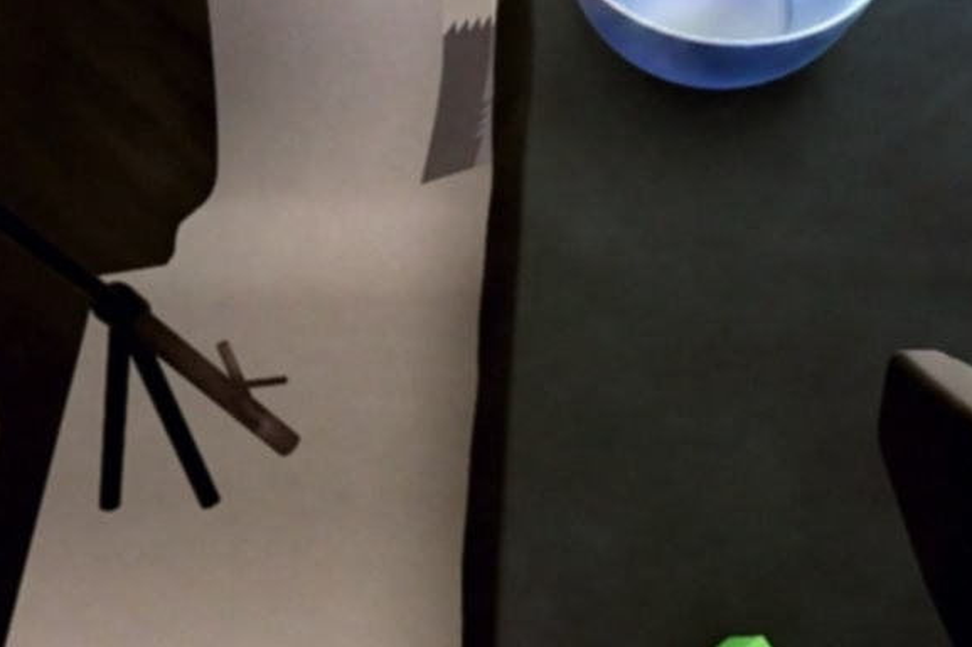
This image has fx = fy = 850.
1. Tell me whether the spot at 758,105 is left or right of the end effector.
[A] right
[B] left
A
2. How far should I advance the hand so its fingertips are level with the spot at 758,105?
[A] 60.9 cm
[B] 33.5 cm
B
